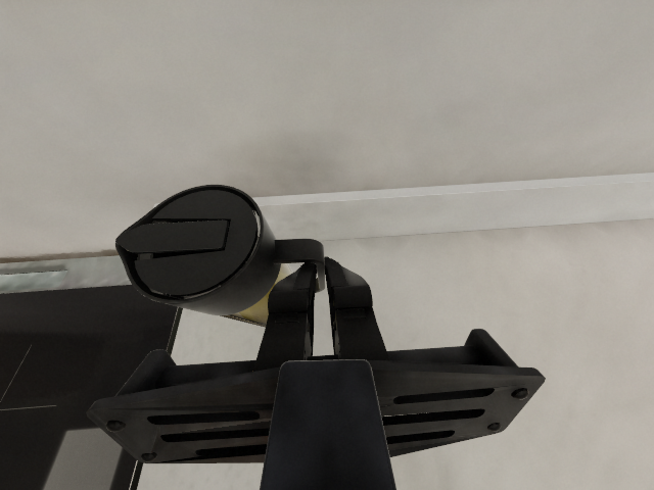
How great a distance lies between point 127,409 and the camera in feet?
0.20

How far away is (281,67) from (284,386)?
192 millimetres

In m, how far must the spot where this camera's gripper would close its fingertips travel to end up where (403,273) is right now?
0.19

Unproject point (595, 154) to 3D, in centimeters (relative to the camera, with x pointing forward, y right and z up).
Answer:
(23.9, 31.9, 10.8)

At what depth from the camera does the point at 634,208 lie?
0.33 meters

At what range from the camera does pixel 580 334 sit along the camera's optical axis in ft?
0.91

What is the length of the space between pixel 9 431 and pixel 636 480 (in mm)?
696

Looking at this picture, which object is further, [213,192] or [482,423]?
[213,192]

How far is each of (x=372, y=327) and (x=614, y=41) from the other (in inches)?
10.64

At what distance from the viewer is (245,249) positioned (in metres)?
0.11

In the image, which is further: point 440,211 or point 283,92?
point 440,211

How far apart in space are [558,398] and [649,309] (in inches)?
8.30

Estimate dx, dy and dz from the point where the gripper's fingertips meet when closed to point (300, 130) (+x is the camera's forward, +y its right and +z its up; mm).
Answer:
(11, -19, 121)

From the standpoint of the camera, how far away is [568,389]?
9.75 inches

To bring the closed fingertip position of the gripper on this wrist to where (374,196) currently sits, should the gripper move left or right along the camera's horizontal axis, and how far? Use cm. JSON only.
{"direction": "right", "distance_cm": 6.8}

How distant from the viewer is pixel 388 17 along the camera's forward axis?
5.02 inches

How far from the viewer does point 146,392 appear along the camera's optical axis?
61mm

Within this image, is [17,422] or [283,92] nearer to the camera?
[283,92]

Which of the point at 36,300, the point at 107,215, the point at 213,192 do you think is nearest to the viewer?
the point at 213,192

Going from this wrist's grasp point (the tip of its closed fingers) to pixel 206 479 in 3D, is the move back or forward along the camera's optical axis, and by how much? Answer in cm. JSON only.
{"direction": "forward", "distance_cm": 3.9}

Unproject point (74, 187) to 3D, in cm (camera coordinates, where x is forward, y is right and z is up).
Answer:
(22.9, -28.8, 6.6)

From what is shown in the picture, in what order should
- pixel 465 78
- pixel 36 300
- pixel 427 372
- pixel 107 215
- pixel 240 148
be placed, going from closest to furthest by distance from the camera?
pixel 427 372, pixel 465 78, pixel 240 148, pixel 107 215, pixel 36 300

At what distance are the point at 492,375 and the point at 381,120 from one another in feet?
0.65

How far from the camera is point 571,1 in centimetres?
12.7

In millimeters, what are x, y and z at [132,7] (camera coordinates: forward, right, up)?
(117, -113, 138)

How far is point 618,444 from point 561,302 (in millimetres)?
157

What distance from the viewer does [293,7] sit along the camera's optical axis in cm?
12.1
